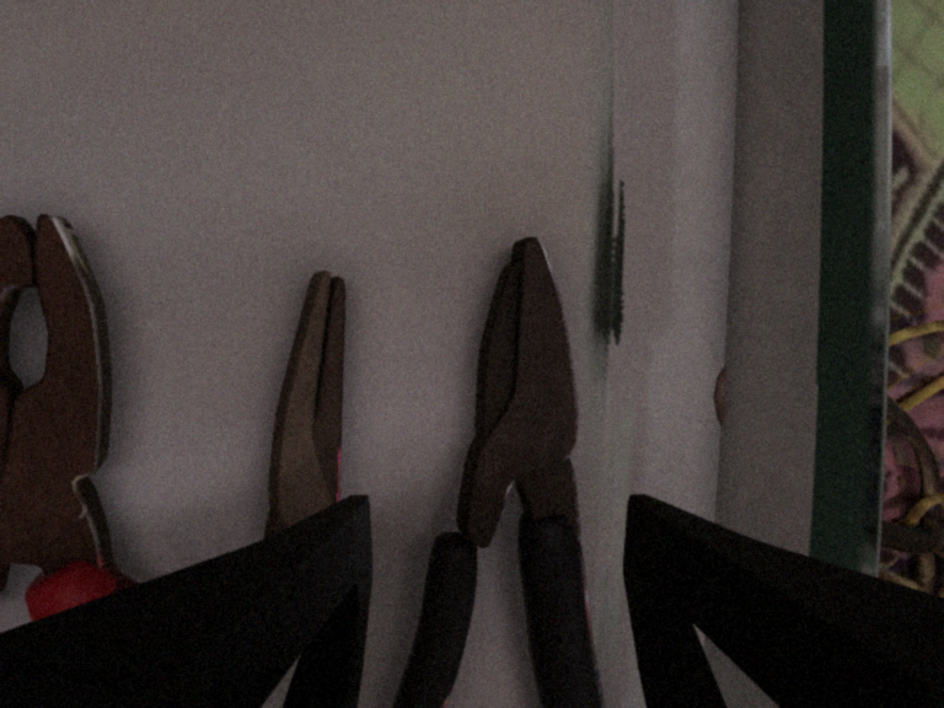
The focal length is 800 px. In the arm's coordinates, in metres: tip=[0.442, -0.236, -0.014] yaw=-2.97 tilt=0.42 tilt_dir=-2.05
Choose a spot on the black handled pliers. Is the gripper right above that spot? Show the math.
Black handled pliers: at (527, 417)
Going straight down, the gripper lands at: (404, 453)
Gap right in the picture ~ 0.027 m
Gap up in the picture ~ 0.010 m
Picture right, in the arm's axes = (cos(yaw), sin(yaw)) = (cos(-2.97), sin(-2.97)) = (-0.985, -0.171)
Picture up, in the arm's axes = (-sin(yaw), cos(yaw)) = (0.171, -0.985)
Move = gap right * picture right + gap up * picture up = 0.027 * (-0.985, -0.171) + 0.010 * (0.171, -0.985) = (-0.025, -0.014) m
Target = tip + move = (0.442, -0.236) + (-0.025, -0.014) = (0.417, -0.250) m
Length of the move = sqrt((-0.025)**2 + (-0.014)**2) = 0.029 m
Lined up (within 0.02 m)? 0.029 >= 0.02, so no
